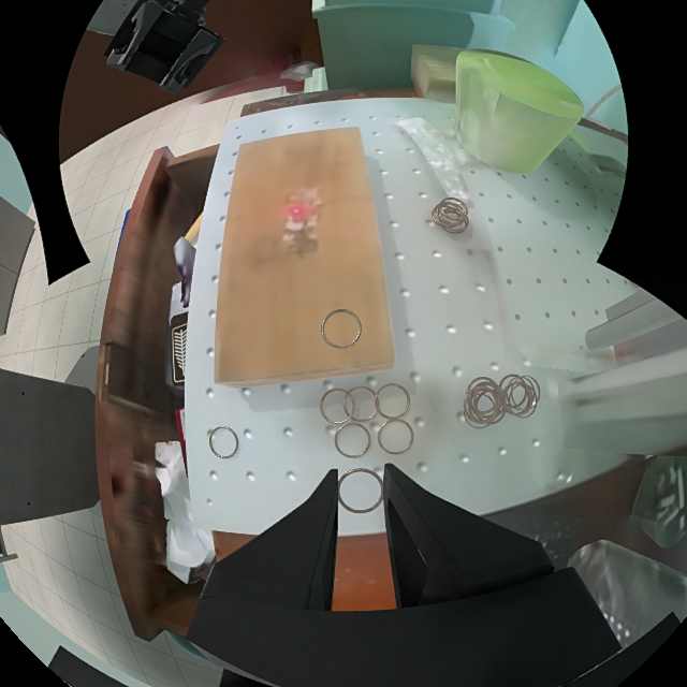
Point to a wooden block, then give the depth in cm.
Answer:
(290, 192), 17.2 cm

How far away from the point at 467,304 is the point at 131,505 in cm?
34.9

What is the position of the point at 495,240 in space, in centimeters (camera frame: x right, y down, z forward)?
(10.5, -7.1, 18.2)

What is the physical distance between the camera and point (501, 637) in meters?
0.026

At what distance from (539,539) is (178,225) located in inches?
20.26

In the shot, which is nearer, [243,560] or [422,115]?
[243,560]

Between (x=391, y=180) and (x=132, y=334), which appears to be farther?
(x=132, y=334)

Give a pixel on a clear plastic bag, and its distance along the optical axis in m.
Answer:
(440, 154), 0.199 m

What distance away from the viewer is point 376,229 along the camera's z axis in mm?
160

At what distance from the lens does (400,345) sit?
171 mm

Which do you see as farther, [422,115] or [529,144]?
[422,115]

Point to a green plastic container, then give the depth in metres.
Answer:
(495, 112), 0.144 metres

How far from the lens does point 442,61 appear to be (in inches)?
8.53

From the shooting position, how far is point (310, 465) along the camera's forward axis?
6.27 inches

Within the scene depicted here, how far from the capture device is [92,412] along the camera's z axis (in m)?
0.334

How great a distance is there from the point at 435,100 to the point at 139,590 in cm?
58.4

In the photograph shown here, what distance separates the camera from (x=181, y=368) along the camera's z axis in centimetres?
27.3

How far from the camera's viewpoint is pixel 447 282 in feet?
0.583

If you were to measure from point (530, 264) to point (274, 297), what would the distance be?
0.558ft

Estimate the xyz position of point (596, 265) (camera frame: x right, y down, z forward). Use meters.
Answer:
(0.197, -0.061, 0.172)
